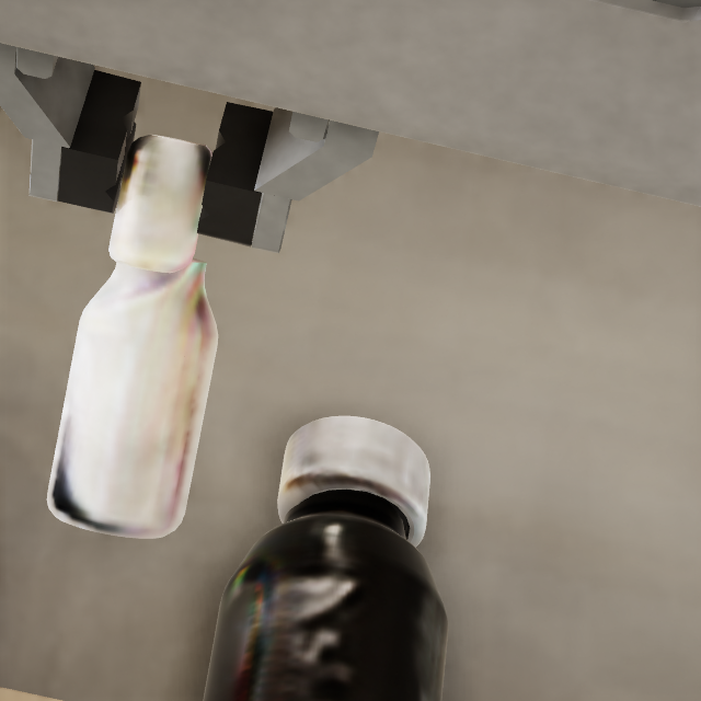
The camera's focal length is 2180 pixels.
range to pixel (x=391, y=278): 51 cm.
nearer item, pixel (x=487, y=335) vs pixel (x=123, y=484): Pixel (x=123, y=484).
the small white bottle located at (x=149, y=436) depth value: 37 cm.
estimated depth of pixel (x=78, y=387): 37 cm.
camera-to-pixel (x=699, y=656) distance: 47 cm.
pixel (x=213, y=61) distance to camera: 32 cm.
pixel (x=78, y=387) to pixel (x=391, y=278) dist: 15 cm.
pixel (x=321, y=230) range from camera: 52 cm.
